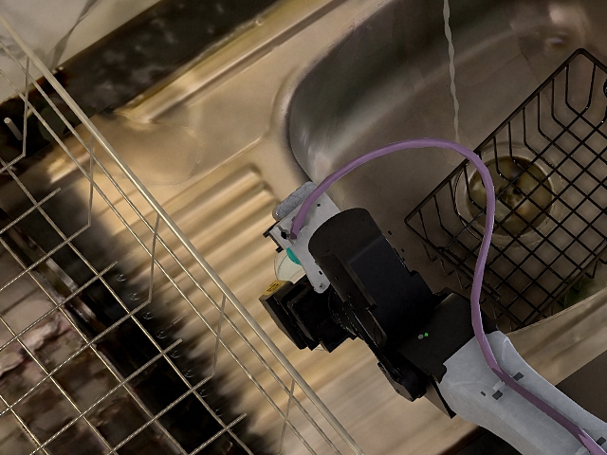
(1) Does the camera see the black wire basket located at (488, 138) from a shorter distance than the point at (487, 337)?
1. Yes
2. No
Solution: 2
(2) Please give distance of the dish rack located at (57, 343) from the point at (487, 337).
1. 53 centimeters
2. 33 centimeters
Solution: 1
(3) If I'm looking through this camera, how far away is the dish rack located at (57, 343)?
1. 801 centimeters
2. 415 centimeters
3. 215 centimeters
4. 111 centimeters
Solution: 3
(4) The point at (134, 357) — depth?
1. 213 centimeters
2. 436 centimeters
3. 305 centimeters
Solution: 1
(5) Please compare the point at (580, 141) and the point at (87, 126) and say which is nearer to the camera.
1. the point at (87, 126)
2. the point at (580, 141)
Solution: 1
